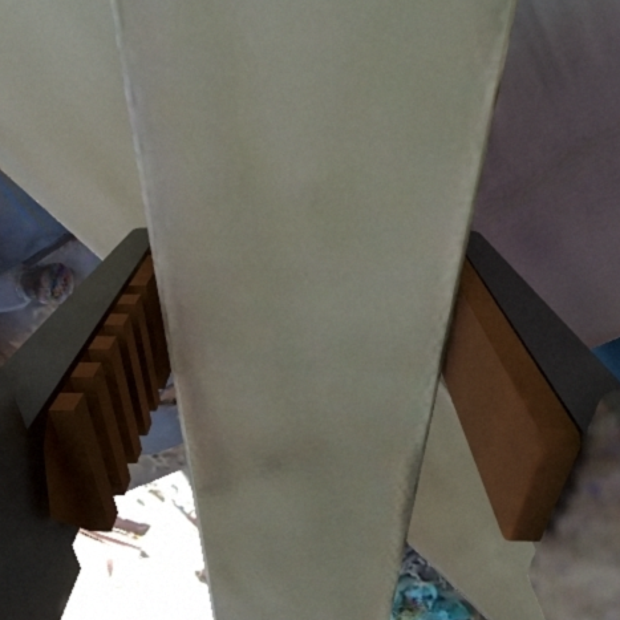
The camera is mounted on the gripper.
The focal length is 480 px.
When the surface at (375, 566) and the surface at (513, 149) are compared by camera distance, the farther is the surface at (513, 149).
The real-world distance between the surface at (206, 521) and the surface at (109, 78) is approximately 0.083 m.
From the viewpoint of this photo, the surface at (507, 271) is 0.060 m away.
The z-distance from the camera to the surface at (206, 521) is 0.081 m.
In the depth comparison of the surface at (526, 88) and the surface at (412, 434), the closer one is the surface at (412, 434).
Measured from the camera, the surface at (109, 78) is 0.090 m away.
